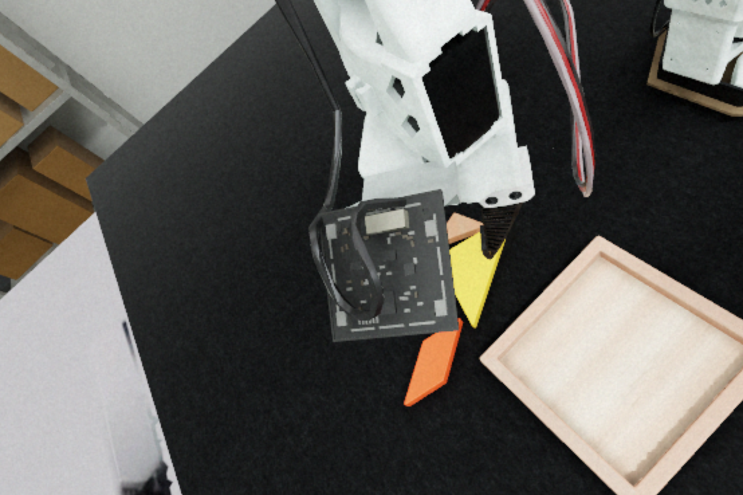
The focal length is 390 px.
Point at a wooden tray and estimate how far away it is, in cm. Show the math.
Location: (631, 327)
Edge pixels: (558, 437), (691, 290)
Size in pixels = √((691 - 558)² + (437 - 290)²) = 198 px
Actual size ≈ 12.1 cm
Distance = focal length × actual size / size in pixels = 390 × 12.1 / 198 = 23.8 cm
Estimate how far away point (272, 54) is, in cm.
59.5
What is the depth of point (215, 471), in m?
0.320
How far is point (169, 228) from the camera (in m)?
0.496
